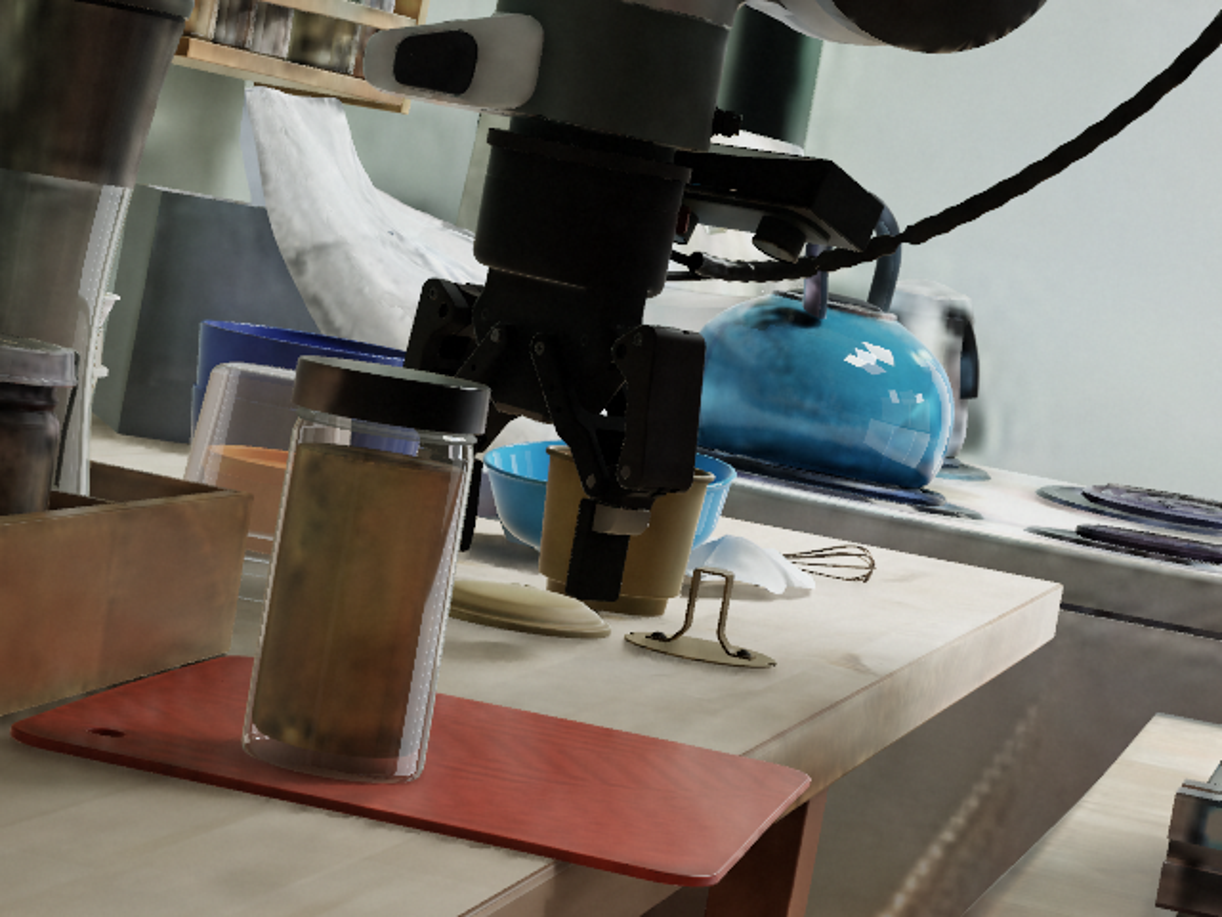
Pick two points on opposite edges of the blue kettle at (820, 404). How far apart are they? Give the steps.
Actual size ≈ 14.1 cm
Endpoints: (782, 290), (844, 475)
Apparent size = √((844 − 782)² + (475 − 290)²) = 195 px
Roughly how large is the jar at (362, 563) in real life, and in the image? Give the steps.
Actual size ≈ 9.1 cm
Endpoints: (328, 777), (385, 424)
Apparent size = √((385 − 328)² + (777 − 424)²) = 358 px
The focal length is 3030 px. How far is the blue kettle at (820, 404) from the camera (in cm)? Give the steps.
Depth = focal length × actual size ÷ apparent size = 3030 × 14.1 ÷ 195 = 219.1 cm
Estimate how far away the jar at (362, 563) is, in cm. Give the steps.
Depth = focal length × actual size ÷ apparent size = 3030 × 9.1 ÷ 358 = 77.0 cm
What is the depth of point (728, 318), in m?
2.103
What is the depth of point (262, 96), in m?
1.591
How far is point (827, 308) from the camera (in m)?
2.094
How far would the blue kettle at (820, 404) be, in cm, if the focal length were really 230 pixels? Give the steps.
Depth = focal length × actual size ÷ apparent size = 230 × 14.1 ÷ 195 = 16.6 cm
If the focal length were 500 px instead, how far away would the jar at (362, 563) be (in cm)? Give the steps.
Depth = focal length × actual size ÷ apparent size = 500 × 9.1 ÷ 358 = 12.7 cm
